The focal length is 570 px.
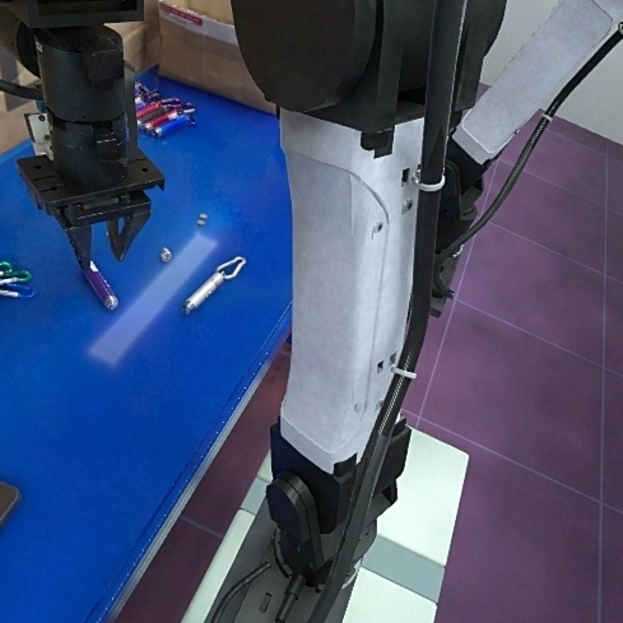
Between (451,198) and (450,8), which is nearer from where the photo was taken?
(450,8)

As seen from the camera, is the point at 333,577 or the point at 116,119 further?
the point at 116,119

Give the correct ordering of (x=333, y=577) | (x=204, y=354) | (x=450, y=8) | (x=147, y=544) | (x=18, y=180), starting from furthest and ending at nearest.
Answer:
1. (x=18, y=180)
2. (x=204, y=354)
3. (x=147, y=544)
4. (x=333, y=577)
5. (x=450, y=8)

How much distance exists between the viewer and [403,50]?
209 millimetres

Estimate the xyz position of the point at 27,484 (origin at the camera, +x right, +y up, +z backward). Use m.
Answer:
(-0.223, -0.137, -0.439)

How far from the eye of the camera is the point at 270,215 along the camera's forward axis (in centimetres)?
74.5

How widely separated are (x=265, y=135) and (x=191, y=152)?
0.425ft

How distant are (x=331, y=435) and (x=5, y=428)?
0.31 m

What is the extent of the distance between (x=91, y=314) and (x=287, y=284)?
0.710 feet

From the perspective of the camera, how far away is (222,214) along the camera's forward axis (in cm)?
72.2

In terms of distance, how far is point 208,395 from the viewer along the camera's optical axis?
0.54 meters

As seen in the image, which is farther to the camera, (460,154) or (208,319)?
(460,154)

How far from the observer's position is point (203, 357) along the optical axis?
0.56 m

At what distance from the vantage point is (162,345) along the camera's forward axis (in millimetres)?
562

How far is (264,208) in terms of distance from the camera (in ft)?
2.47

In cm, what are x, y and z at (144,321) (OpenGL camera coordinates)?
(-16.8, -1.2, -57.8)

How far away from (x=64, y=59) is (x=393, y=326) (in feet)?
0.95

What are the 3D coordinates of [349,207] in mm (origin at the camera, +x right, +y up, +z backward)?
(16, 43, -243)

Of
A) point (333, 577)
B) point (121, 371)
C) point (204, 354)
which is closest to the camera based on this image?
point (333, 577)

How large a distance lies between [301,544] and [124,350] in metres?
0.28

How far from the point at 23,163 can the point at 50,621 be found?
0.35 metres

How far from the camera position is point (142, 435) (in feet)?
1.61

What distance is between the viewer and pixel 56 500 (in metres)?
0.44
